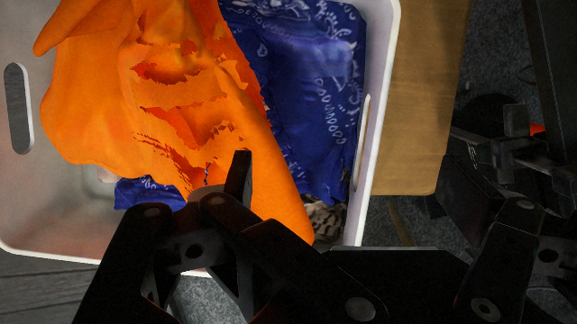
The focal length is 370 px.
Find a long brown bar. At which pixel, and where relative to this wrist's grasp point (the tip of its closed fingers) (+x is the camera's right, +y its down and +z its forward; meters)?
(398, 220), offset (0.302, 0.177, 0.930)

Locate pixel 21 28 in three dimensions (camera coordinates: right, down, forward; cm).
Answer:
(-27.7, -13.9, 38.3)

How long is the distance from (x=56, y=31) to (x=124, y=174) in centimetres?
17.2

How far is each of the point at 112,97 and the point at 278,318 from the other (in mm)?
284

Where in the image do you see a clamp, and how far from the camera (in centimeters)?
[505,153], 38.1 centimeters

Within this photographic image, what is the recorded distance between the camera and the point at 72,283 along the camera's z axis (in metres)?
1.326

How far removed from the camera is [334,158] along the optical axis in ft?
1.310

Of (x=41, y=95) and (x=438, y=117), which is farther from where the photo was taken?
(x=438, y=117)

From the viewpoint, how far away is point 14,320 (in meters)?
1.366

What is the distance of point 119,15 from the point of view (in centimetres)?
27.0

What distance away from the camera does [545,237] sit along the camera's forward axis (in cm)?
11.4

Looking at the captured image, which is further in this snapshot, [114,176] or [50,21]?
[114,176]

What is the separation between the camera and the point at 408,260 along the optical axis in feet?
0.317

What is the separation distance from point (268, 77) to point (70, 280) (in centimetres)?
130.1

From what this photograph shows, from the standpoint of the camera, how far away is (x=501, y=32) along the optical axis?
3.602 feet

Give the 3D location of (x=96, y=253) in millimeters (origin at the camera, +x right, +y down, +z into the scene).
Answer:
(-207, 98, 396)

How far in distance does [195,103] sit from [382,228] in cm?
102.6

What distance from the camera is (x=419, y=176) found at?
51.6 cm
